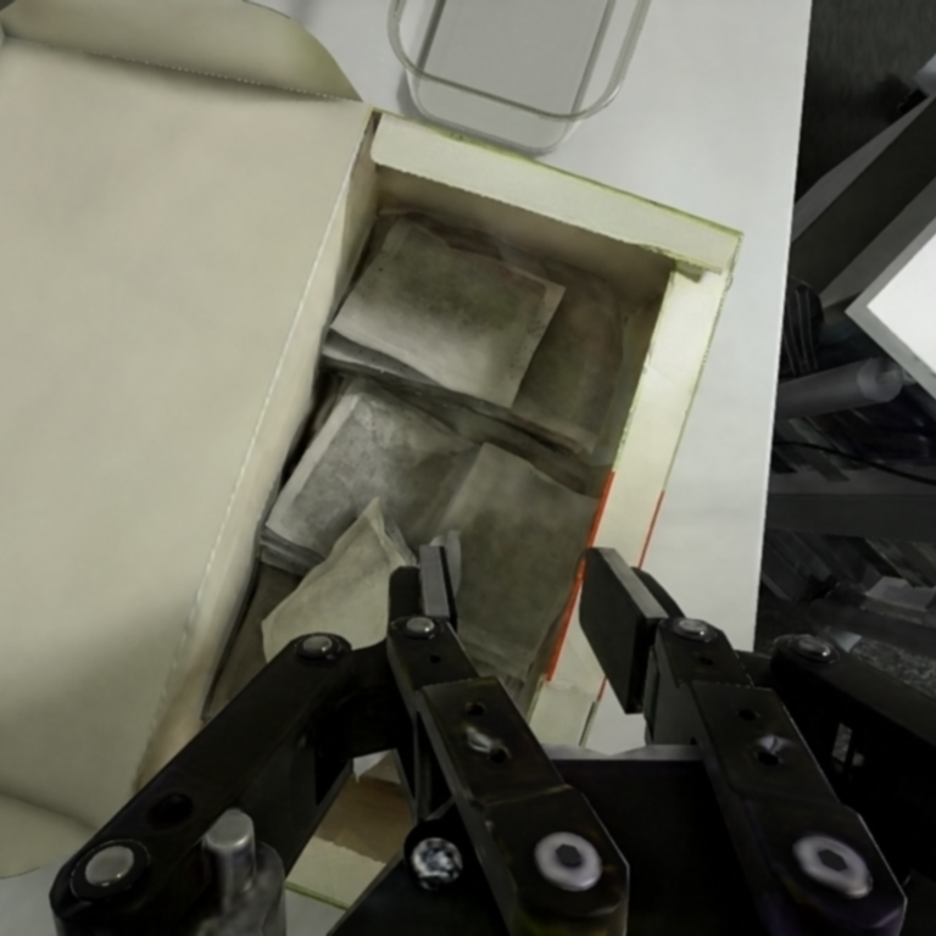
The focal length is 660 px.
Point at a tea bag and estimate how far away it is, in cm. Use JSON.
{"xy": [471, 315], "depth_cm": 26.2}
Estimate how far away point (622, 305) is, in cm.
31.0
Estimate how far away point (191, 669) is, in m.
0.24
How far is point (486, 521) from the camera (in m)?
0.27
